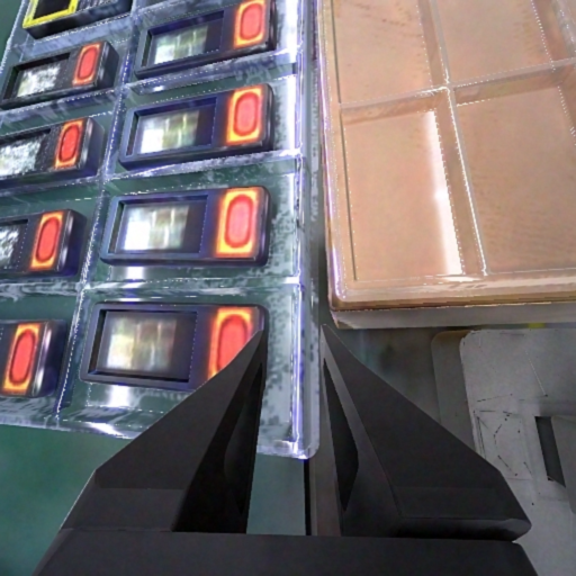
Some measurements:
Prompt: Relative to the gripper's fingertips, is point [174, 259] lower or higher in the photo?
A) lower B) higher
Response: B

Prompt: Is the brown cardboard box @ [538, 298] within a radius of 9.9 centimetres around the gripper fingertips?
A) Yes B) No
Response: B

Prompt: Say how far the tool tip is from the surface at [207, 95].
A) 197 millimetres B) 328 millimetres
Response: A

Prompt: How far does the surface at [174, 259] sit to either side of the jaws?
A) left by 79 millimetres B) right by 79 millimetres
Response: A

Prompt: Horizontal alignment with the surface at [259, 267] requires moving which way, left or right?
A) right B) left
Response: B

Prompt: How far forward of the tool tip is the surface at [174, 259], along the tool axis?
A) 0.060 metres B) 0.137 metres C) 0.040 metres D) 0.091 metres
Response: A

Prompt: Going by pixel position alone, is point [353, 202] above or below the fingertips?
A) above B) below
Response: A

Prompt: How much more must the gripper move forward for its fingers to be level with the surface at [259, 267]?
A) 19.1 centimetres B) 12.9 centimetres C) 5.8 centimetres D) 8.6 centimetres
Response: C

